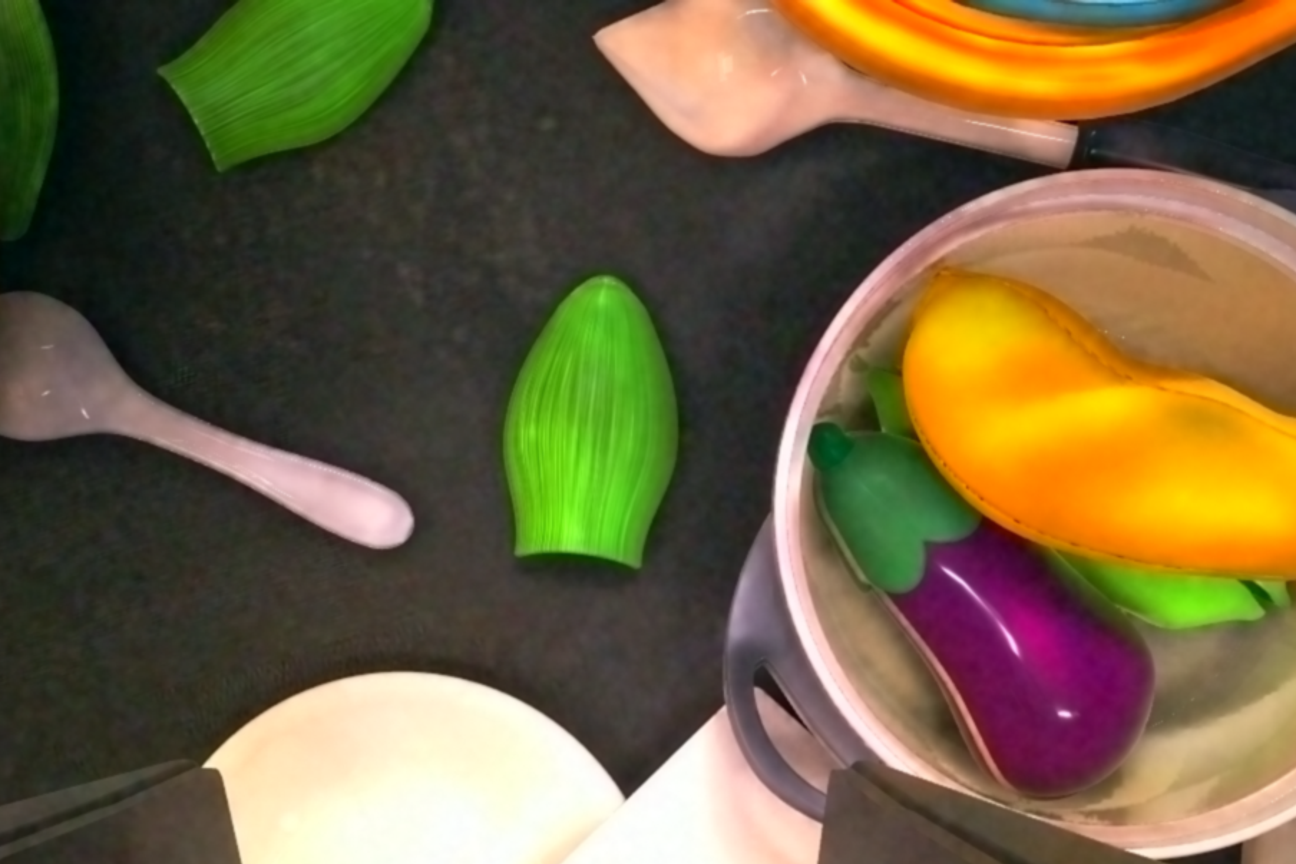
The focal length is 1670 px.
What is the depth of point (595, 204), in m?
0.34
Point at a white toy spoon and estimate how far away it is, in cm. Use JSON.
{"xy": [32, 397], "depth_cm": 33.2}
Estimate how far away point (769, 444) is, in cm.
33.8
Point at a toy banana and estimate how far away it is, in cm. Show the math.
Pixel: (1107, 449)
Edges: (1073, 554), (1160, 365)
Size in the image = √((1160 − 1073)² + (554 − 365)²) = 208 px
Real size ≈ 3.4 cm
Distance = focal length × real size ÷ size in the image = 1670 × 3.4 ÷ 208 = 27.3 cm
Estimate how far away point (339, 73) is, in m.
0.34
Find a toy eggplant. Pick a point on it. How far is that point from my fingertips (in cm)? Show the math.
Where the fingertips would meet: at (527, 822), depth ≈ 9.9 cm
Toy eggplant: at (962, 603), depth ≈ 29.4 cm
Ahead = object depth − fingertip depth = 29.4 − 9.9 = 19.5 cm
Right of the fingertips ≈ 6.7 cm
Down from the fingertips ≈ -0.7 cm
Distance = √(ahead² + right² + down²) = √(19.5² + 6.7² + (-0.7)²) = 20.6 cm
